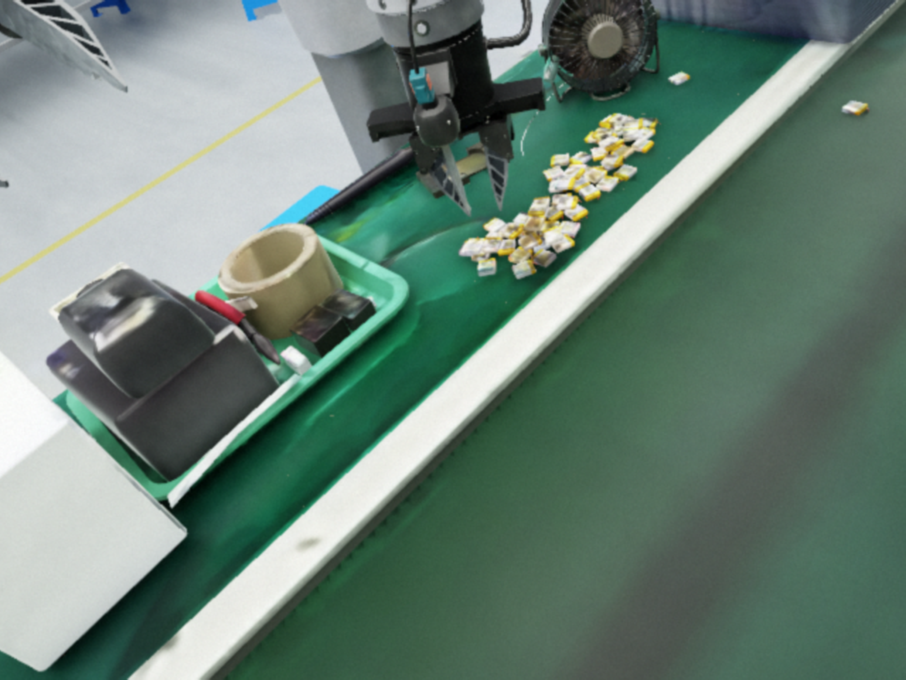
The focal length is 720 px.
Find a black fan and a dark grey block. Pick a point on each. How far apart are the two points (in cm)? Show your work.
Black fan: pixel (600, 38), depth: about 77.6 cm
Dark grey block: pixel (139, 354), depth: about 50.4 cm
Difference in the image plane: about 49.6 cm
Depth difference = 77.6 - 50.4 = 27.2 cm
Distance = sqrt(difference in the image plane^2 + depth difference^2) = sqrt(49.6^2 + 27.2^2) = 56.6 cm
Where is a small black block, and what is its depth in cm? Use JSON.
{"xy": [353, 306], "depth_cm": 63.7}
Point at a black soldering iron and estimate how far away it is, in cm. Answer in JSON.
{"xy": [363, 182], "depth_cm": 80.1}
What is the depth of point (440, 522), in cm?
49.8
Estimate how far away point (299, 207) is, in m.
1.46
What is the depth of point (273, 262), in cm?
70.0
